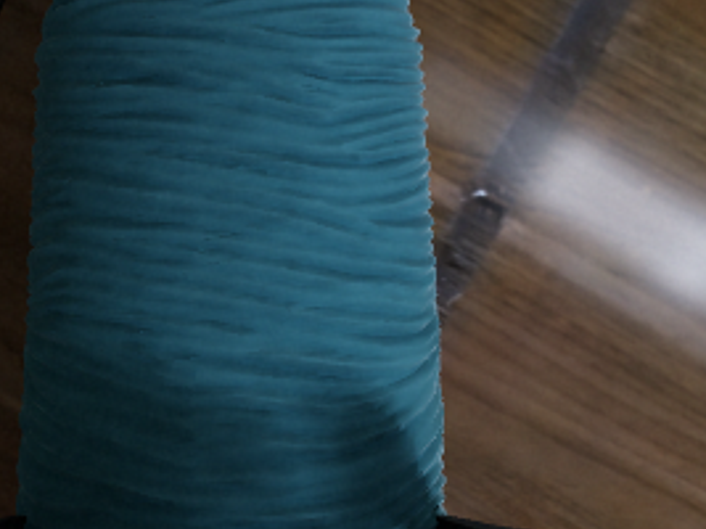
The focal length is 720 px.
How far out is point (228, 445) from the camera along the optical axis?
0.457 feet

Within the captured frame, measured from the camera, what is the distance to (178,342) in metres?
0.14

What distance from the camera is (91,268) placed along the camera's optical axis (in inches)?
5.66

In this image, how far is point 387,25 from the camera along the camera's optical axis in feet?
0.53

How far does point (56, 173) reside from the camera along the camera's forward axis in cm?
15.2

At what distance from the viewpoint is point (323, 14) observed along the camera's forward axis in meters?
0.15

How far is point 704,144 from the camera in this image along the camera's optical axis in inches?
12.65

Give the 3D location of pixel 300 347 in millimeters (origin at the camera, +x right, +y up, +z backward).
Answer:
(-11, -16, -144)

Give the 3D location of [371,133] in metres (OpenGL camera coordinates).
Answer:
(0.003, 0.029, -0.154)

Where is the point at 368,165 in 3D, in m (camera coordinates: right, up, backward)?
(0.003, 0.022, -0.154)

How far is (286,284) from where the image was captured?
0.14 m

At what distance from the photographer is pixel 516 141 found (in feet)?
1.02
